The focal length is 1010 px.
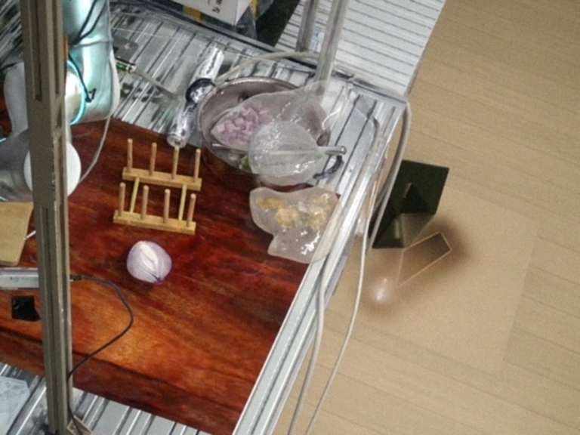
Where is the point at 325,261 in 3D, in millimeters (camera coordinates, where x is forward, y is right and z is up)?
(1986, 70, -87)

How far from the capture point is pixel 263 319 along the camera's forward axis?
6.123ft

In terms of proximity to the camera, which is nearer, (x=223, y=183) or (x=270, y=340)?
(x=270, y=340)

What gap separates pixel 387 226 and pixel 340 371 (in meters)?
0.425

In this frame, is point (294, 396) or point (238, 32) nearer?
point (238, 32)

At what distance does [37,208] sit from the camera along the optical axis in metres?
1.228

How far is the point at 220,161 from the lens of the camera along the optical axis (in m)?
2.000

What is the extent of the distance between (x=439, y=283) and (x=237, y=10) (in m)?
1.033

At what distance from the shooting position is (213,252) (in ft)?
6.366

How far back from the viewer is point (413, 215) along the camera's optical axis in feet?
9.013

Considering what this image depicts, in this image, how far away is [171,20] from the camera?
2.326 meters

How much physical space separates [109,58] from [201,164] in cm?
53.7

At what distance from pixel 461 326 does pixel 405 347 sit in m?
0.184

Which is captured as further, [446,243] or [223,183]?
[446,243]

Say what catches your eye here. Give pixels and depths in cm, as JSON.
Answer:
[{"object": "purple onion", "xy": [146, 270], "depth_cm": 184.3}, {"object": "plastic bag", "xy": [308, 211], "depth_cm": 195.0}, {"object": "wooden rack", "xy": [180, 227], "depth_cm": 194.4}]

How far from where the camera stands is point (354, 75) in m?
2.295

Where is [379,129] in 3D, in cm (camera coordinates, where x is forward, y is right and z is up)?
(220.1, 19.5, 19.1)

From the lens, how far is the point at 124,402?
1.719 m
